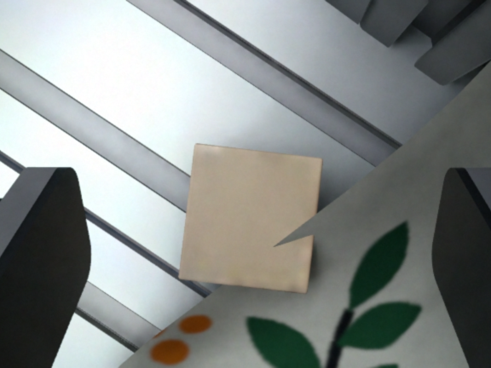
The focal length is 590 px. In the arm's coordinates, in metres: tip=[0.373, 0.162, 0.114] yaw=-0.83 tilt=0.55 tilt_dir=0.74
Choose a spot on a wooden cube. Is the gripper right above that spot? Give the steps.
Wooden cube: at (239, 204)
Going straight down, the gripper lands at: (262, 212)
Gap right in the picture ≈ -0.005 m
Gap up in the picture ≈ 0.002 m
Picture right, in the arm's axes = (cos(yaw), sin(yaw)) = (cos(-0.83), sin(-0.83)) = (0.675, -0.738)
Picture up, in the arm's axes = (-sin(yaw), cos(yaw)) = (0.738, 0.675)
Move = gap right × picture right + gap up × picture up = -0.005 × (0.675, -0.738) + 0.002 × (0.738, 0.675) = (-0.002, 0.005) m
New position = tip + move = (0.373, 0.162) + (-0.002, 0.005) = (0.371, 0.167) m
Length of the move = √((-0.002)² + 0.005²) = 0.005 m
Lined up (within 0.02 m)? 0.005 < 0.02, so yes
